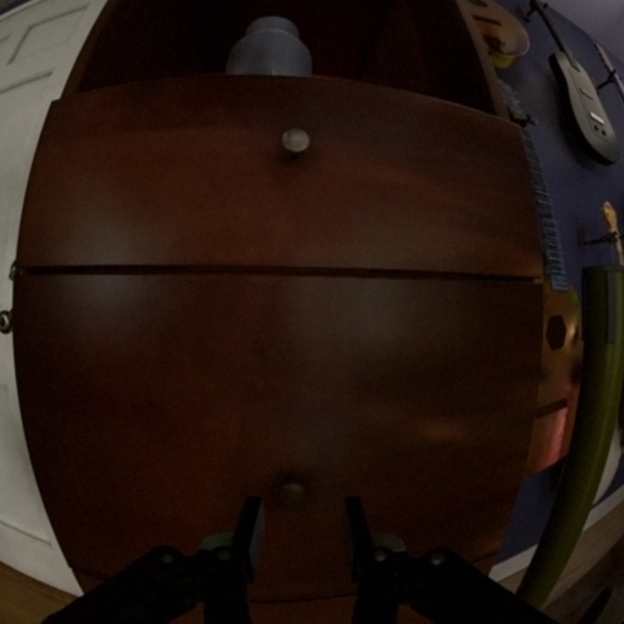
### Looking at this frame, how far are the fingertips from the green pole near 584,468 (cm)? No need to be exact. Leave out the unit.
40

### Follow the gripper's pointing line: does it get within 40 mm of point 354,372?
No.

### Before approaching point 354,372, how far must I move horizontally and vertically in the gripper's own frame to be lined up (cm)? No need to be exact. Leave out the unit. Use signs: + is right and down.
(3, -6)

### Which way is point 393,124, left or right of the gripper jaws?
right

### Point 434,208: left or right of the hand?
right

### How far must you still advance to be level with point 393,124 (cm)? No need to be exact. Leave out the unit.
4

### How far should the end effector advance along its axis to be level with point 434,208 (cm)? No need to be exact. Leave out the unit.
4

